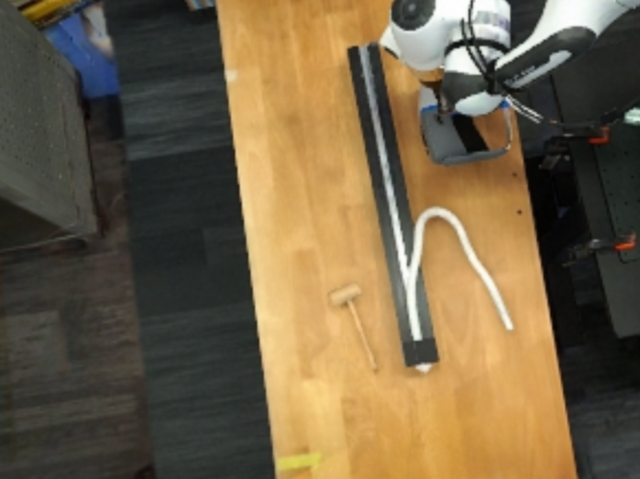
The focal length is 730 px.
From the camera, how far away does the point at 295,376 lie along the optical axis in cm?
148.8

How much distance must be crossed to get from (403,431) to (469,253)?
38.7 cm

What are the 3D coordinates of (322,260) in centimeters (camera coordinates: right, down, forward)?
(0.8, 4.5, 153.4)

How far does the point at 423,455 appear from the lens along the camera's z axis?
1.43m

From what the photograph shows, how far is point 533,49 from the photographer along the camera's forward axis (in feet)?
3.23

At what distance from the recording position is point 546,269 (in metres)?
2.10

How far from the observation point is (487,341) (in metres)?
1.46

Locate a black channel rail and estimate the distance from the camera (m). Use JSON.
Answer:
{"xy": [374, 126], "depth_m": 1.534}

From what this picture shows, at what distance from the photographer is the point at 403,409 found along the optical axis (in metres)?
1.45

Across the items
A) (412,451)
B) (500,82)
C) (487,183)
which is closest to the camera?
(500,82)

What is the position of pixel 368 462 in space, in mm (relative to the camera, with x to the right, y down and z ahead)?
(97, 448, 1436)

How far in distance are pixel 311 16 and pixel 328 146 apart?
0.29 m

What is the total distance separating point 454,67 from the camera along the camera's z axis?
43.20 inches

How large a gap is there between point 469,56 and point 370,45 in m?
0.52

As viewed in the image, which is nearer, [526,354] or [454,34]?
[454,34]

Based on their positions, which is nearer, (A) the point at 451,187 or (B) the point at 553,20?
(B) the point at 553,20

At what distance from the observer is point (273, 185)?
1.58m

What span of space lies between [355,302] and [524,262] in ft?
1.18
